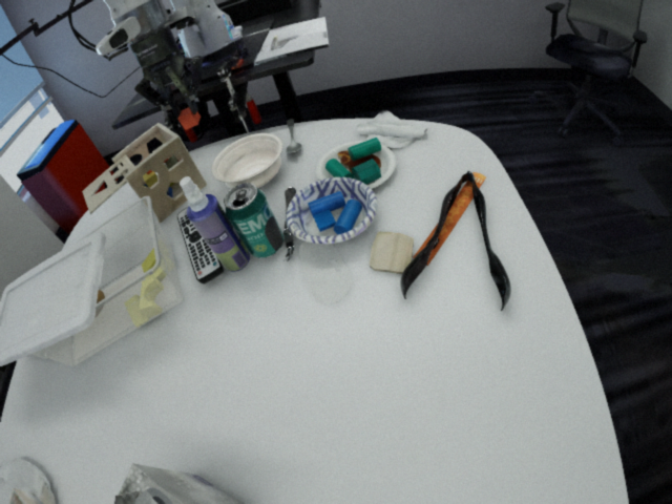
What's the front-to-back distance from the white bin lid at (60,296) to the wooden shape sorter cube at (156,161), relative to the camera? Report lengths in inches. Leave out the unit. -> 6.3
What's the front-to-back distance from the crumpled white cloth at (385,124) to the chair at (561,49), relative to the camera? Report lengths in inches. Leave out the unit. -> 27.1
What's the front-to-back distance from point (466,417) to the purple spray bottle at (226,233), relative to the camera? Report lengths in inches. Leave out the unit. -> 5.5
What's the front-to-back distance from point (411,248) to the white bowl at (254,150), relative to the camera? Report lengths in inches. Leave out the unit. -> 8.3
